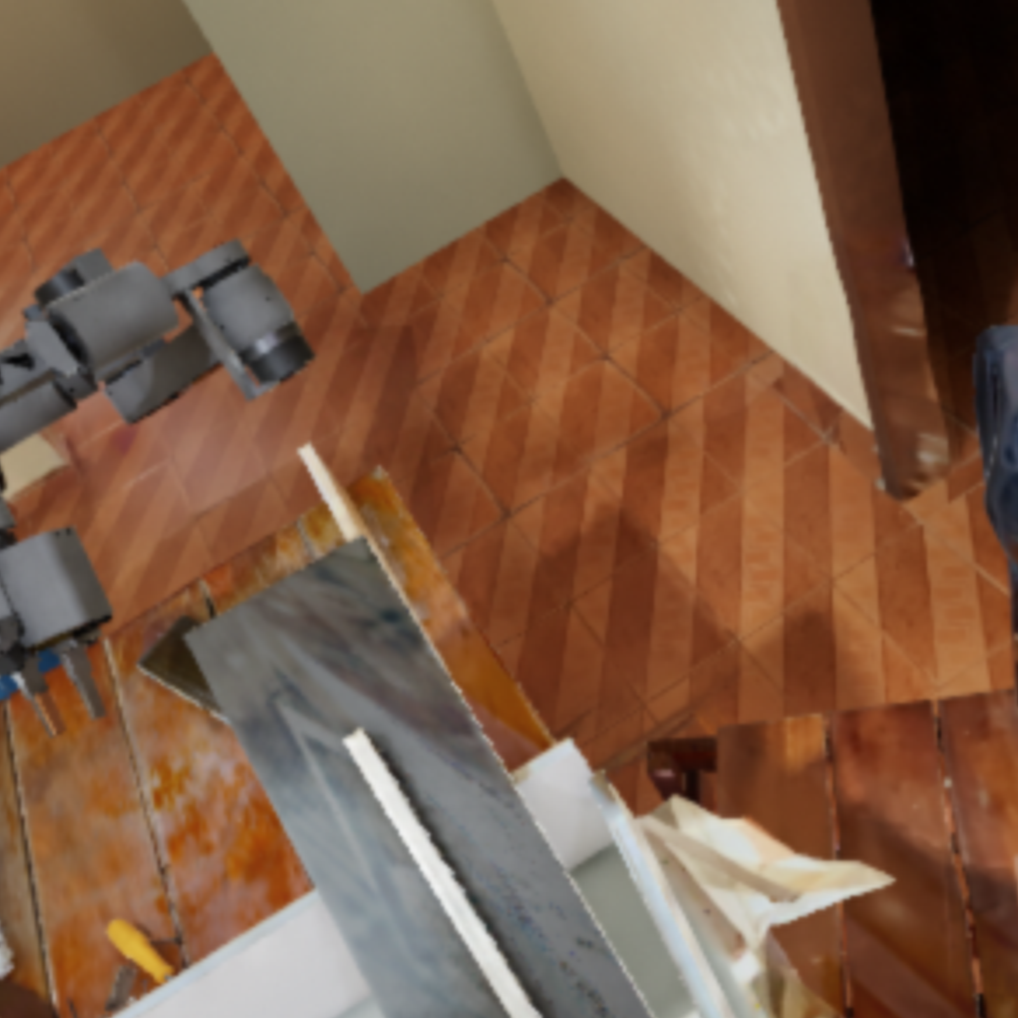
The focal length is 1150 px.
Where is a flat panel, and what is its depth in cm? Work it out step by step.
Pixel: (474, 890)
Edges: (360, 972), (559, 859)
Span in the image = sqrt((559 - 360)**2 + (972 - 859)**2) = 229 px
Actual span ~ 16.5 cm
Distance from the camera = focal length * actual span / span in the image = 1150 * 16.5 / 229 = 82.9 cm
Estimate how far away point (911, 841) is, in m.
1.273
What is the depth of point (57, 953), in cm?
112.4
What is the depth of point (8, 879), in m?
1.205
